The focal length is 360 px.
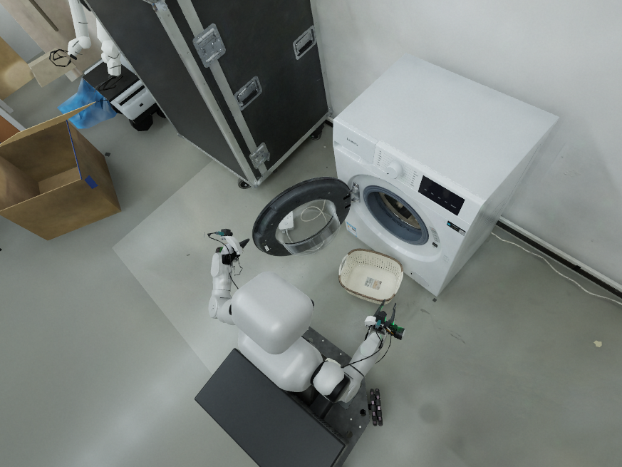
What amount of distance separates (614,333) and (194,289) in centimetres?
207.0

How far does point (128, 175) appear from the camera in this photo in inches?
100.92

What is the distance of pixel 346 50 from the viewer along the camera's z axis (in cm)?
180.0

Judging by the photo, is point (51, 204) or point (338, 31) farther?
point (51, 204)

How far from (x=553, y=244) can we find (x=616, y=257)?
0.247 metres

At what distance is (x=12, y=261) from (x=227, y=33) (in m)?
2.172

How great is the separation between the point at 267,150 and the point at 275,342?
56.60 inches

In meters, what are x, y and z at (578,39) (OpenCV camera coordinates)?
(0.771, -0.560, 1.062)

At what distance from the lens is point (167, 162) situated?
255.9cm

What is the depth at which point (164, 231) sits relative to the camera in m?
2.279

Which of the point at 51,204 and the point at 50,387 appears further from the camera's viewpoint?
the point at 51,204

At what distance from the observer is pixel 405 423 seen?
5.157 feet

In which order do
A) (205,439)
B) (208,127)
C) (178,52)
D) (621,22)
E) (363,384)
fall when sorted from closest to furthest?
(621,22), (178,52), (363,384), (205,439), (208,127)

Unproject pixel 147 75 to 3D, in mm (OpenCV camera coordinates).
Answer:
(-876, -839, 1901)

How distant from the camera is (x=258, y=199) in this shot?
226.6cm

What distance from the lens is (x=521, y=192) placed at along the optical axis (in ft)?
5.415

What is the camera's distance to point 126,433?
68.69 inches
